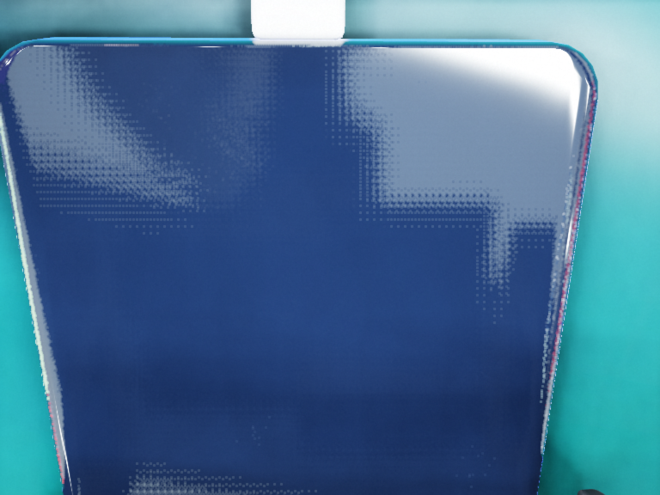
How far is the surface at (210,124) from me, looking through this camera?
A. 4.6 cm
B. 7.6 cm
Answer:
B
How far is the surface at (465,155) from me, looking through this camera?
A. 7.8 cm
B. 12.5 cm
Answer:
A
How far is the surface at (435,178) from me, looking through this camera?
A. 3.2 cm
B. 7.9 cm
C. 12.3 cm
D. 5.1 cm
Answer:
B
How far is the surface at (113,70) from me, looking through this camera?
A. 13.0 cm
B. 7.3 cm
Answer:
B
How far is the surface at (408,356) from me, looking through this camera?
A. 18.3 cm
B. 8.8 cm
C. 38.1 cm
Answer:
B
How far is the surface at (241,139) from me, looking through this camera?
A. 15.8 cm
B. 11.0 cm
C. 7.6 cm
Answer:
C
